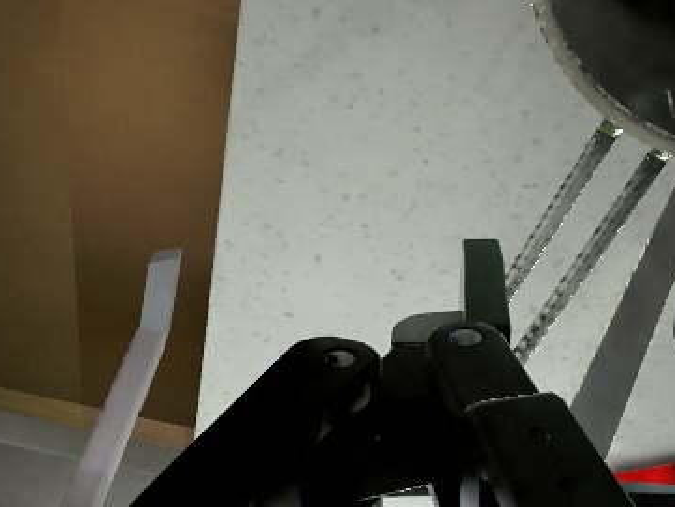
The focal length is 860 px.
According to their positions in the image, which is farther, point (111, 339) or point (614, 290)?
point (111, 339)

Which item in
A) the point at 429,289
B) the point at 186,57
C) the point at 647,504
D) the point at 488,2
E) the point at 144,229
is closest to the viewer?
the point at 647,504

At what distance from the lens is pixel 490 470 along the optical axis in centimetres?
9.4

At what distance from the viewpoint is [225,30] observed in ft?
4.709

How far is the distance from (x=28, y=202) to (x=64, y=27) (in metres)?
0.421

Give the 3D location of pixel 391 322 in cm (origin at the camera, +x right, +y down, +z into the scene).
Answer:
(3.2, 4.1, 50.8)

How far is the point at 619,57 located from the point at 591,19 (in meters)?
0.017

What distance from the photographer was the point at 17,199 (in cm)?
176.1

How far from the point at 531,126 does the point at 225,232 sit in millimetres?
179

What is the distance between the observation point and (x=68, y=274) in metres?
1.882

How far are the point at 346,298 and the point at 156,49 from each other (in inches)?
42.93

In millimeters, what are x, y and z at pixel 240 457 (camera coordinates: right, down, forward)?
(-11, 23, 100)

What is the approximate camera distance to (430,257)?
469 millimetres

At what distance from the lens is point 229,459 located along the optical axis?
10.0 centimetres

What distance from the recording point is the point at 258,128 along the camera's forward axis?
432 mm

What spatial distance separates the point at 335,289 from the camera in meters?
0.497

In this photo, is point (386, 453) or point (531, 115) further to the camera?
point (531, 115)
